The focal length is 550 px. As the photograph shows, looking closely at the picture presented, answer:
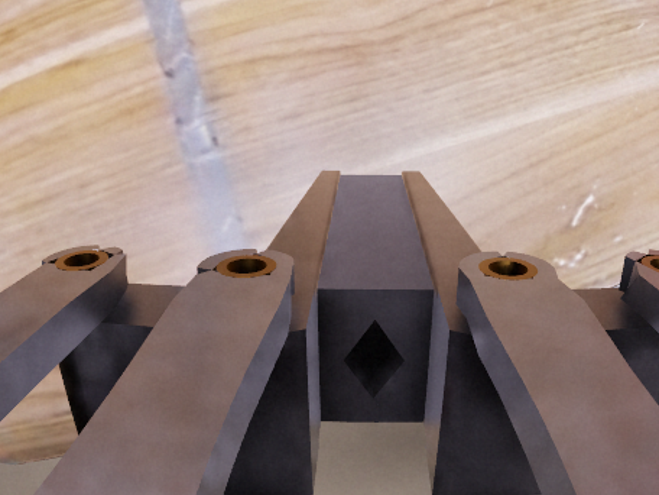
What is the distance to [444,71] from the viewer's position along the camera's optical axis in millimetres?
273

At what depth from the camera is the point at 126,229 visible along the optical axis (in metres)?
0.28

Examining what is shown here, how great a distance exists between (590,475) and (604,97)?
0.31 m

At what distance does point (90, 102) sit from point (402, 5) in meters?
0.17

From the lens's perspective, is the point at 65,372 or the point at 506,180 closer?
the point at 65,372

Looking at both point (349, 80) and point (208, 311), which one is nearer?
point (208, 311)

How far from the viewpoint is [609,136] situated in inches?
11.15

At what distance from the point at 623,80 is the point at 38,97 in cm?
33.0

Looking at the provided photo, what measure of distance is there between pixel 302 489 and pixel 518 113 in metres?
0.26

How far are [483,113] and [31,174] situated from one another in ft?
0.81

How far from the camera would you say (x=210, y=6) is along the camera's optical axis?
26.2cm

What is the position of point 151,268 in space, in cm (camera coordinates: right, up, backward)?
(-9.4, -1.2, -28.3)

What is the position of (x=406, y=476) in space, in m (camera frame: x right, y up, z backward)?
(0.185, -0.564, -1.272)

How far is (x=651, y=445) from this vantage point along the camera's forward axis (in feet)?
0.09

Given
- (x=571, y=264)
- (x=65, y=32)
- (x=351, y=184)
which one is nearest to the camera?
(x=351, y=184)

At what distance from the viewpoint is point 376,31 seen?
0.27 metres

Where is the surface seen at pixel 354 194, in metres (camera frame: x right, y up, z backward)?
(0.005, 0.010, -0.104)

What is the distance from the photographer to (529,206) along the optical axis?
287 millimetres

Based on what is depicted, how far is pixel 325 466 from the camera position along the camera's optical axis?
125.5cm

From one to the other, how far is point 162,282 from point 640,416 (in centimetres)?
27.7

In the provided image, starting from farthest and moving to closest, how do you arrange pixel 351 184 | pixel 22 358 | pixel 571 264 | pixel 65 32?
1. pixel 571 264
2. pixel 65 32
3. pixel 351 184
4. pixel 22 358

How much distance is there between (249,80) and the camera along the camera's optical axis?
0.27 metres

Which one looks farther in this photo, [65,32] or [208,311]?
[65,32]
